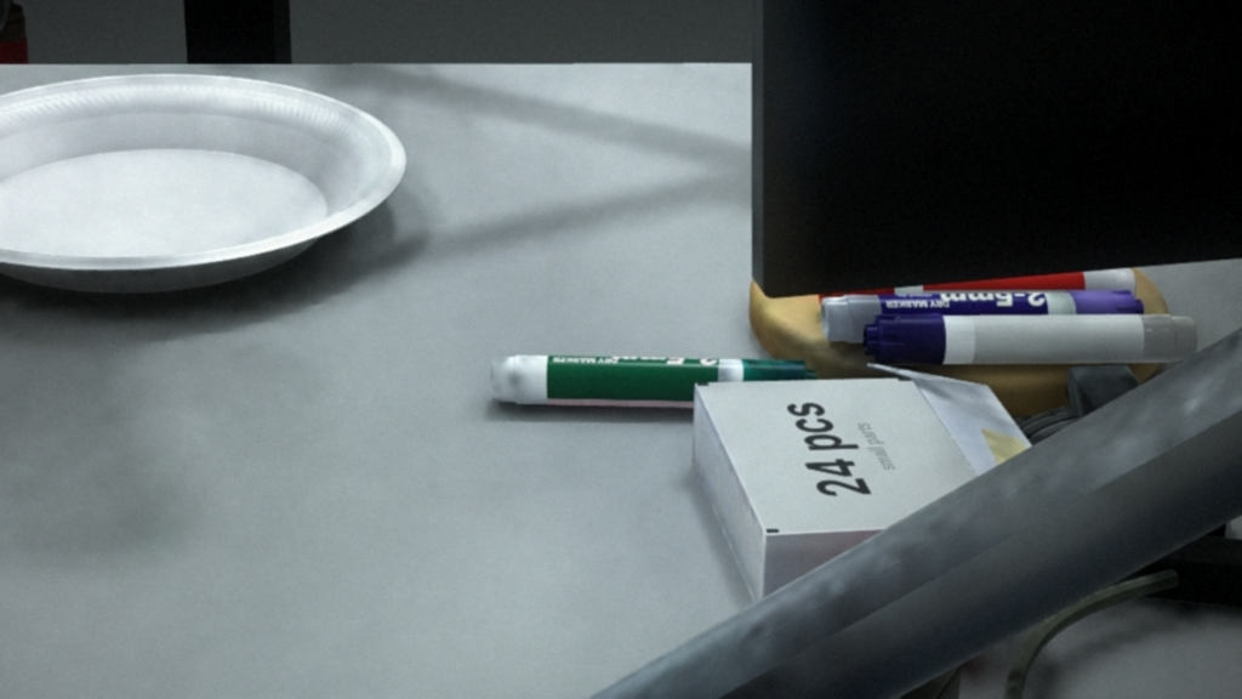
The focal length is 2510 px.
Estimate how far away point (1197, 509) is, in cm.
49.8
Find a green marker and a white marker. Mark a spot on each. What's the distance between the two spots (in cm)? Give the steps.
Green marker: at (636, 375), depth ≈ 94.0 cm
White marker: at (1071, 330), depth ≈ 94.5 cm
Difference across the image ≈ 16.5 cm
Depth difference = 94.5 - 94.0 = 0.5 cm
Distance = sqrt(difference across the image^2 + depth difference^2) = sqrt(16.5^2 + 0.5^2) = 16.5 cm
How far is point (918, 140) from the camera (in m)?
0.645
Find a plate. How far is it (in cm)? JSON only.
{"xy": [255, 180], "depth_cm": 114.3}
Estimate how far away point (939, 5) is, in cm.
63.3
